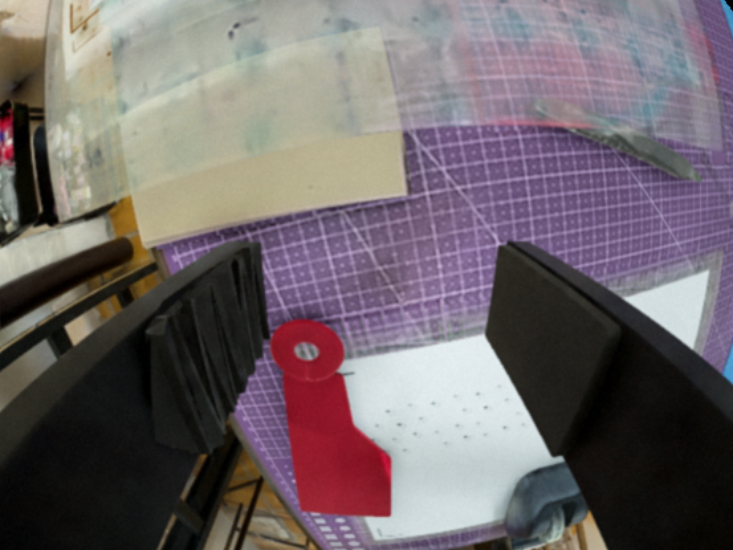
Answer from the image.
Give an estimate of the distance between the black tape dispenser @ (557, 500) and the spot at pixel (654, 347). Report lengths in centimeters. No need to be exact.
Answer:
23
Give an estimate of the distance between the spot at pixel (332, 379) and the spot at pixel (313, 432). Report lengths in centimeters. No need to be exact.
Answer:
4
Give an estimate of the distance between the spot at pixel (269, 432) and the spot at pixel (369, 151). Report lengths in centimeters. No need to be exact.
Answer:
18
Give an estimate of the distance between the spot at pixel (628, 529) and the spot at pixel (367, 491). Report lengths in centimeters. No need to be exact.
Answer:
22
